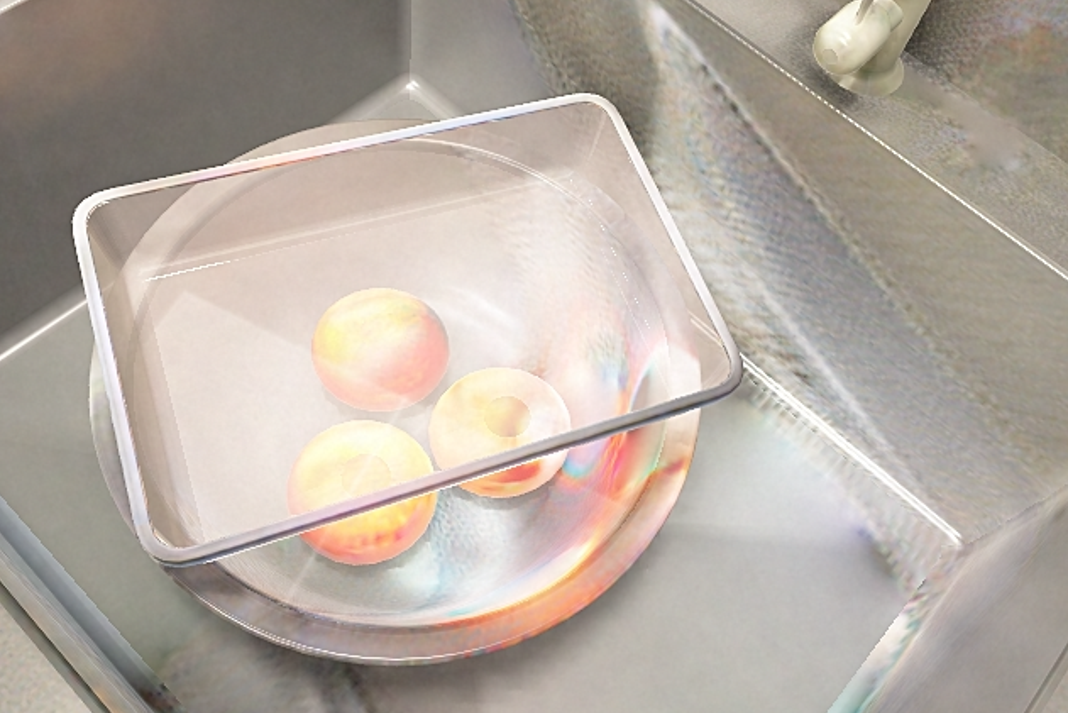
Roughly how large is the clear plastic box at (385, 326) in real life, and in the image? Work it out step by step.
Physical size ≈ 28.9 cm
Endpoints: (104, 386), (695, 262)
Size in pixels = √((695 − 104)² + (386 − 262)²) = 604 px
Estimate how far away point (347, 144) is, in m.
0.52
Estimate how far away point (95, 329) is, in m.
0.45
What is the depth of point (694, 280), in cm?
50.9
